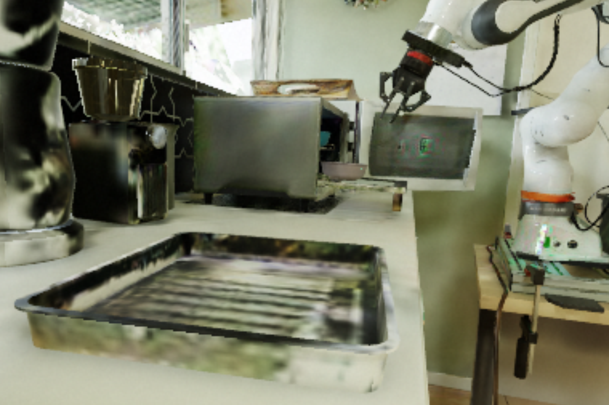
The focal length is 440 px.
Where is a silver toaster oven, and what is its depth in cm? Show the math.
Location: (258, 173)
Edges: (294, 211), (303, 96)
Size in the image = √((303 − 294)² + (211 − 96)²) = 115 px
Actual size ≈ 27.0 cm
Distance = focal length × actual size ÷ size in the image = 440 × 27.0 ÷ 115 = 103.3 cm
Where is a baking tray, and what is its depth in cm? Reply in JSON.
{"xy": [330, 295], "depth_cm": 41.1}
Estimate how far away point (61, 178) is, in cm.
50.6
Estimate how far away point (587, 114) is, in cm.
98.8
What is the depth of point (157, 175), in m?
0.773
